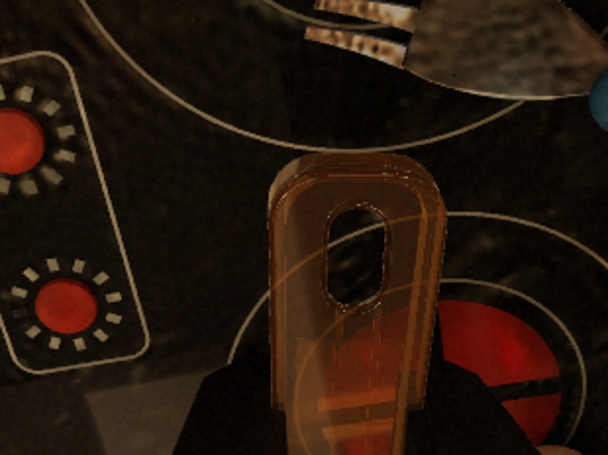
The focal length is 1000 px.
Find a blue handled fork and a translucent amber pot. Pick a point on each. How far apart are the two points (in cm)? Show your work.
Blue handled fork: pixel (465, 24), depth ≈ 17.1 cm
Translucent amber pot: pixel (383, 357), depth ≈ 13.2 cm
Gap across the image ≈ 5.3 cm
Depth gap = 17.1 - 13.2 = 3.9 cm
Straight-line distance = √(gap across the image² + depth gap²) = √(5.3² + 3.9²) = 6.6 cm
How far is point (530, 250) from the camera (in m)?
0.20
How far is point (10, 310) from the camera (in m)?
0.20
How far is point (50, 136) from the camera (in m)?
0.18
